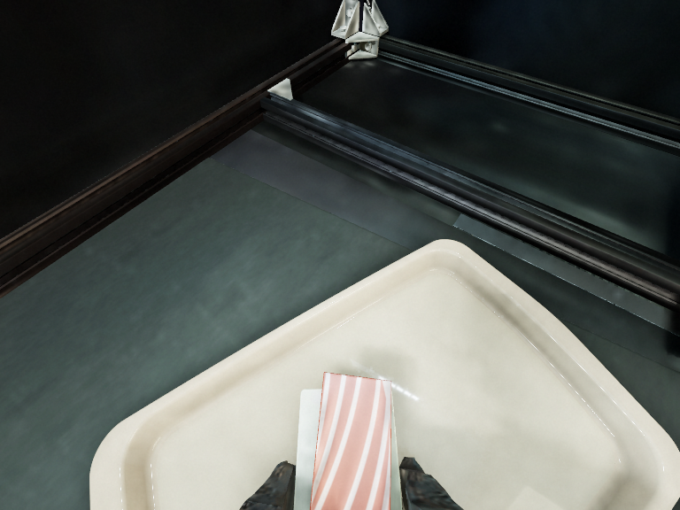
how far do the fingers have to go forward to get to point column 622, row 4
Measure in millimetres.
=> 205 millimetres.
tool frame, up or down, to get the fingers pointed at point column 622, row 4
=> Up.
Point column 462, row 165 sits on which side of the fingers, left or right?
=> Right.
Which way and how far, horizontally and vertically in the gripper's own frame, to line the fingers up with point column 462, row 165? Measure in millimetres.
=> Right by 100 millimetres, then up by 118 millimetres.
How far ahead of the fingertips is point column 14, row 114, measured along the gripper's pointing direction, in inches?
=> 3.5 inches.
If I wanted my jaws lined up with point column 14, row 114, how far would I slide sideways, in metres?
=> Left by 0.183 metres.
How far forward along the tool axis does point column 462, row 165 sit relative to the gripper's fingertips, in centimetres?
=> 17.1 centimetres.
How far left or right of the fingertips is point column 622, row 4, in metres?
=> Right by 0.236 metres.
